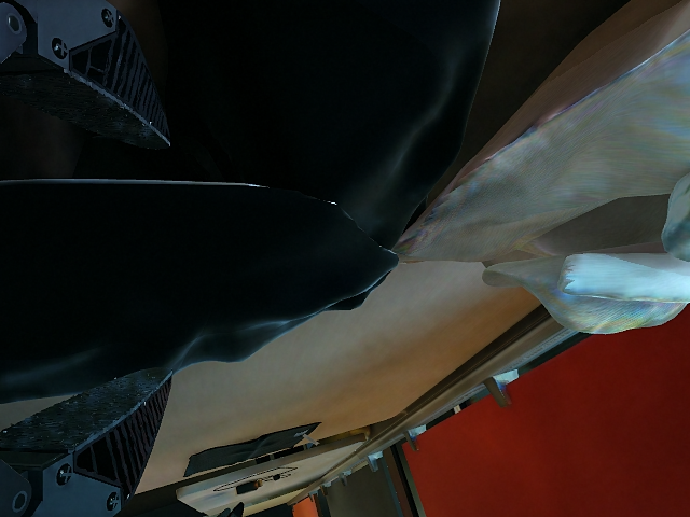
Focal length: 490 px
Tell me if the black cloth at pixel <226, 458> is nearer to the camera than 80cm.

No.

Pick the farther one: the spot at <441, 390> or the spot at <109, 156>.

The spot at <441, 390>.

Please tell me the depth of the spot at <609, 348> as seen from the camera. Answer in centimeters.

Roughly 79.5cm.

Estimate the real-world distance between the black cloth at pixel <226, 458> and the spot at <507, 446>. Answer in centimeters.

Roughly 70.0cm.

